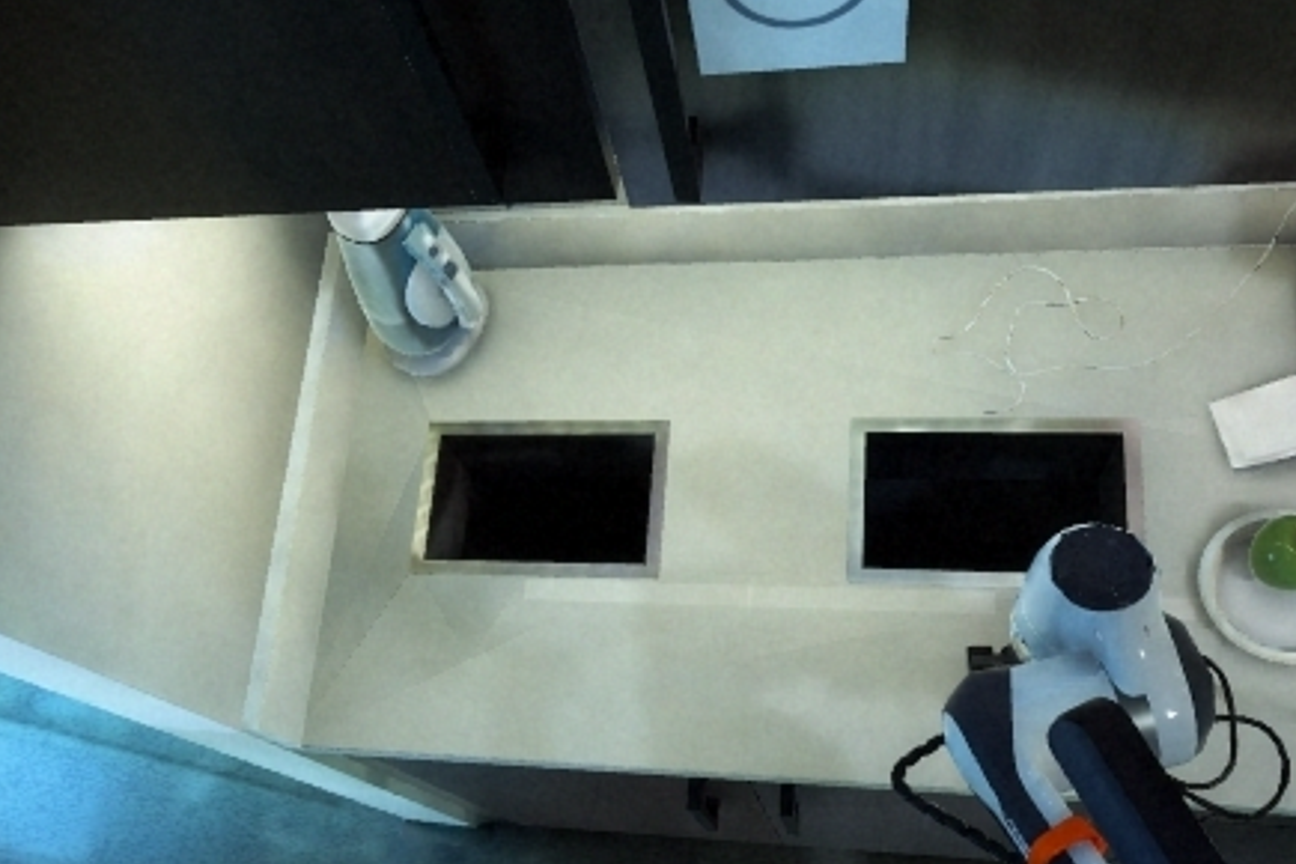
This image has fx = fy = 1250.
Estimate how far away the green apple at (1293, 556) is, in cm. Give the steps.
Actual size ≈ 7.1 cm
Endpoints: (1293, 515), (1293, 592)
Apparent size = 592 - 515 = 77 px
Depth = focal length * actual size / apparent size = 1250 * 7.1 / 77 = 115.3 cm
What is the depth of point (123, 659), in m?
1.062
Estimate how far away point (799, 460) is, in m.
1.345
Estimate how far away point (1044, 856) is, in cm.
81.4
